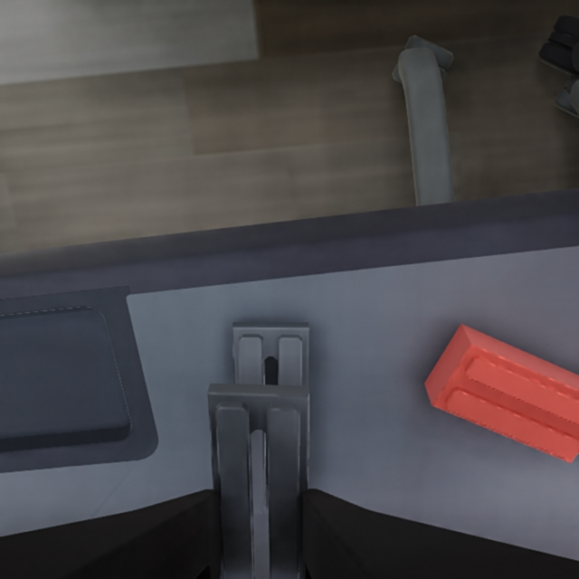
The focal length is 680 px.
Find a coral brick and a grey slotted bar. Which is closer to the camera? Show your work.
Coral brick: at (544, 393), depth ~ 13.4 cm
Grey slotted bar: at (231, 428), depth ~ 10.5 cm
Compare the depths: 10.5 < 13.4
Answer: grey slotted bar
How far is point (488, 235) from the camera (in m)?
0.135
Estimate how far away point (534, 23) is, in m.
0.696
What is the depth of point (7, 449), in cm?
15.7
